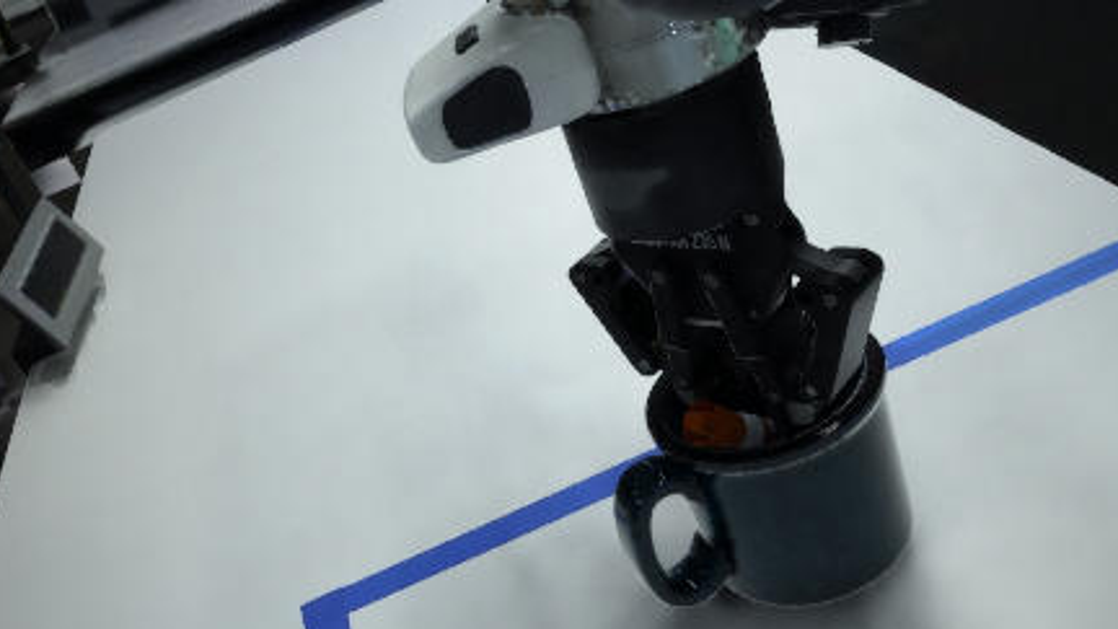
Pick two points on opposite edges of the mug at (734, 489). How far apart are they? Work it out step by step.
True span: about 12.4 cm
Edge pixels: (613, 513), (900, 457)
Apparent span = sqrt((900 - 613)^2 + (513 - 457)^2) = 292 px
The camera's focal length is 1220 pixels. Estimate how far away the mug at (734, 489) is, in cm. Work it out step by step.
Distance = focal length * true span / apparent span = 1220 * 12.4 / 292 = 51.8 cm
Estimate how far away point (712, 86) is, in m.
0.415
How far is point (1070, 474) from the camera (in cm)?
54.5
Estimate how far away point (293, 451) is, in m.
0.814
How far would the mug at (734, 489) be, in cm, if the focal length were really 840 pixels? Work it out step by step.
Distance = focal length * true span / apparent span = 840 * 12.4 / 292 = 35.7 cm
